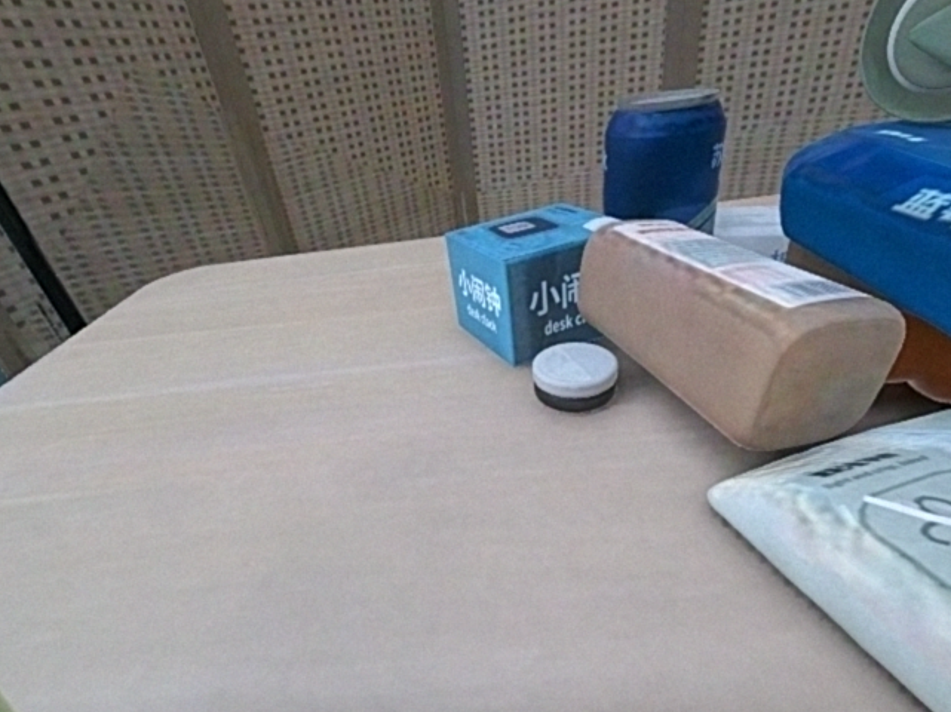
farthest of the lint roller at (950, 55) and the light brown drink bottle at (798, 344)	the lint roller
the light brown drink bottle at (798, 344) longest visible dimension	13.2 centimetres
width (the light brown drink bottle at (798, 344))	7.1 centimetres
